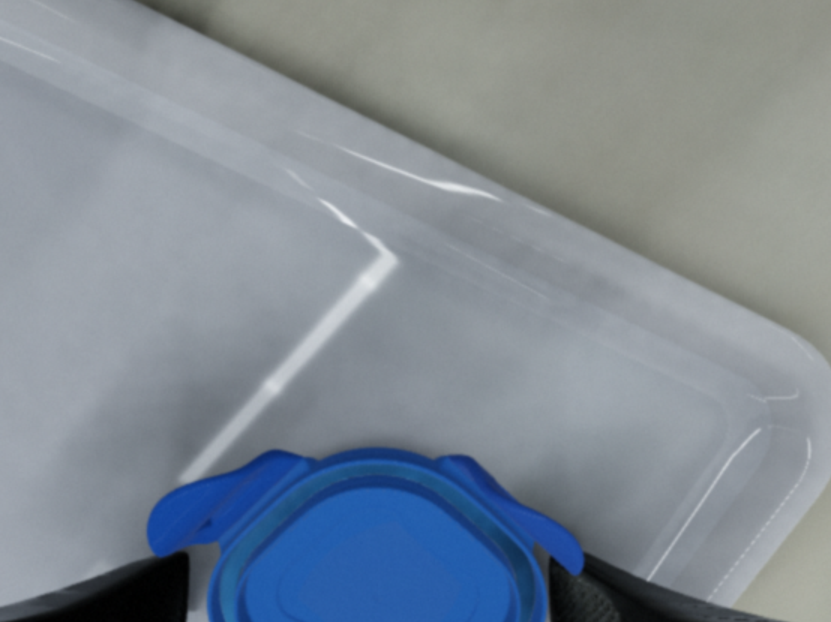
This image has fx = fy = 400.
The gap between the jaw tips and the surface at <828, 591> is about 13 cm.
